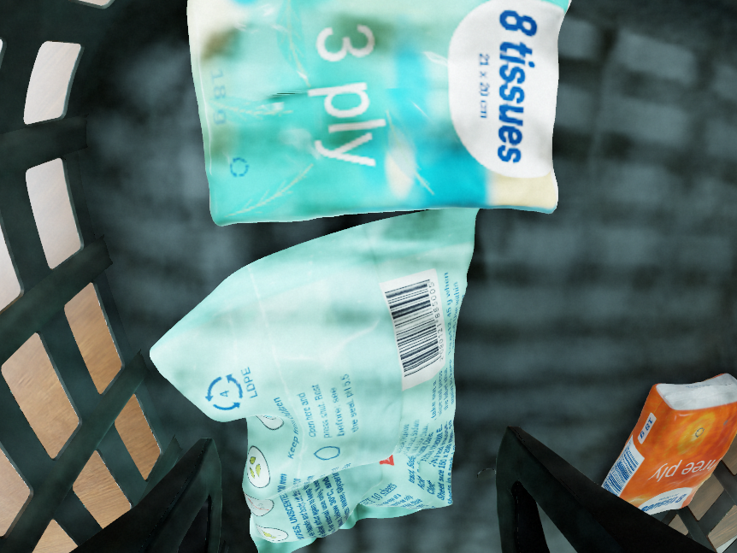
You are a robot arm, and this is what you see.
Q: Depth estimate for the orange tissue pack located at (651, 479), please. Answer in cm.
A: roughly 13.7 centimeters
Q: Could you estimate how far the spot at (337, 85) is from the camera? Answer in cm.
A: roughly 7.1 centimeters
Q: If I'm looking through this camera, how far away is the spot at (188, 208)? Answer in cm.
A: roughly 10.5 centimeters
